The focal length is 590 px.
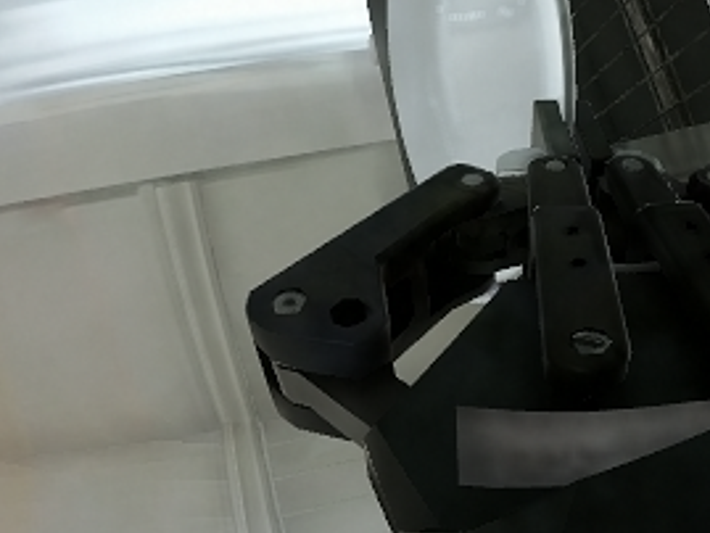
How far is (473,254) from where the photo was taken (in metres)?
0.124

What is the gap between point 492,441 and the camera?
0.223 ft

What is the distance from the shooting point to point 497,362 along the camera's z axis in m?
0.082

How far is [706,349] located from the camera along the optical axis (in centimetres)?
7.6

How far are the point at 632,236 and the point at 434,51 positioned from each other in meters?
0.189

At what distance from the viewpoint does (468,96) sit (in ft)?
0.774

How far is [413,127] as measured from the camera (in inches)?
11.40

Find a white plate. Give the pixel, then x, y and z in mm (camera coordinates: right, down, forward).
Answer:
(479, 27), at (46, -90, 208)

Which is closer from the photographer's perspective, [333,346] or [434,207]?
[333,346]

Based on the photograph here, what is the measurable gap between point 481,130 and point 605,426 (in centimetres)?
18.3

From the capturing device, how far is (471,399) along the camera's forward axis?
0.077 meters

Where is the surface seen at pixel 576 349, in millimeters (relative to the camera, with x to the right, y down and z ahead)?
(28, 11, 72)

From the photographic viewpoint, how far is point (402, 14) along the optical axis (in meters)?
0.271

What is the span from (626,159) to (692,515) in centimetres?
9.8

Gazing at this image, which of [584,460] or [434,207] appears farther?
[434,207]

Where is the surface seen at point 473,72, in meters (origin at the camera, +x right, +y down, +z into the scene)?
(0.046, -0.077, 0.224)

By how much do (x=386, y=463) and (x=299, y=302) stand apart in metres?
0.030
